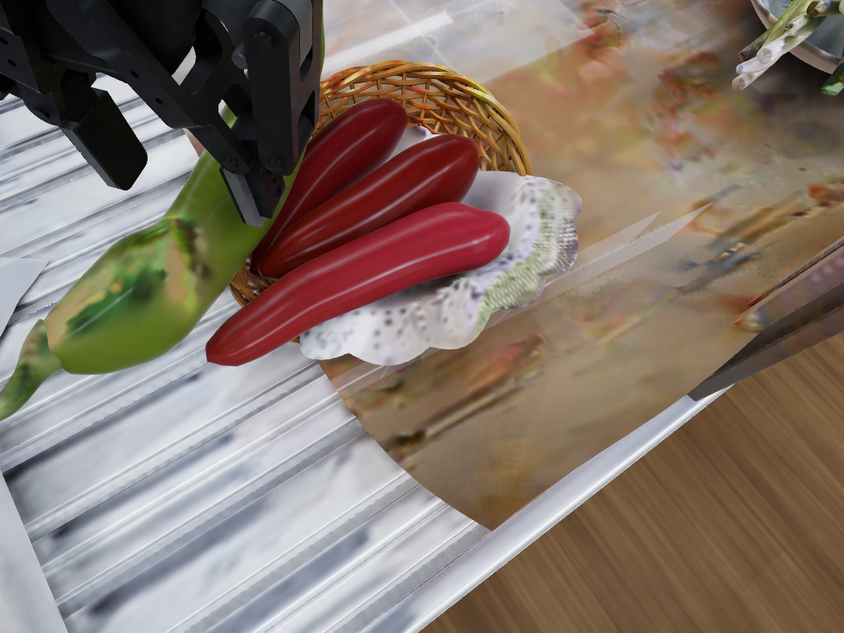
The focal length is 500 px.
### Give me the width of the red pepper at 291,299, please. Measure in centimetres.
approximately 3.3 cm

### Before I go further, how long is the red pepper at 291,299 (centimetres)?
approximately 15.3 cm

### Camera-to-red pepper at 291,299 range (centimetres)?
approximately 22.9 cm

